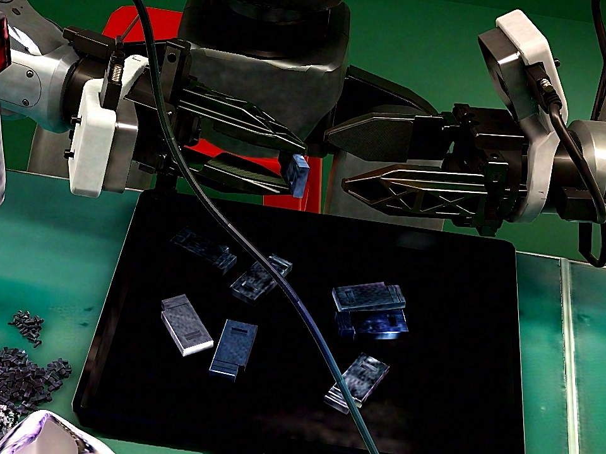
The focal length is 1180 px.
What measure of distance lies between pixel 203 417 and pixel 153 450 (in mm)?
33

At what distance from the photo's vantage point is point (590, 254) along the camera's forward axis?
71.2 centimetres

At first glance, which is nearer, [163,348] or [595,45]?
[163,348]

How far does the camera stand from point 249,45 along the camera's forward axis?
875mm

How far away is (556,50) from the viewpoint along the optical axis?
91.89 inches

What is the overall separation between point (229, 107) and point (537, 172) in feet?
0.578

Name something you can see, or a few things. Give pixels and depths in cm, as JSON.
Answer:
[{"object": "blue-grey rectangular block", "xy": [292, 169], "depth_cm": 66.3}]

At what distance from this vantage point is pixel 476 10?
241.9 cm

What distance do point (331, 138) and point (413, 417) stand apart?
6.58 inches

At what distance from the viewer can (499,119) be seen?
26.49 inches

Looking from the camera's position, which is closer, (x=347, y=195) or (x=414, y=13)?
(x=347, y=195)

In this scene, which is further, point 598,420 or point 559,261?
point 559,261

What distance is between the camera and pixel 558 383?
2.301 ft

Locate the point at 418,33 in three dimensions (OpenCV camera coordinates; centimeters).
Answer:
(22.7, -38.3, 233.1)

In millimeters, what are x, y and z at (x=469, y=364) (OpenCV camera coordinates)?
(98, 81, 699)

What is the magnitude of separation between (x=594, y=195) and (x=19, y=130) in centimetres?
149.3

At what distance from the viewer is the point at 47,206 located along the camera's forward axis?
0.771m

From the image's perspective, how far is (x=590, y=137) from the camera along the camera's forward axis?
0.676 metres
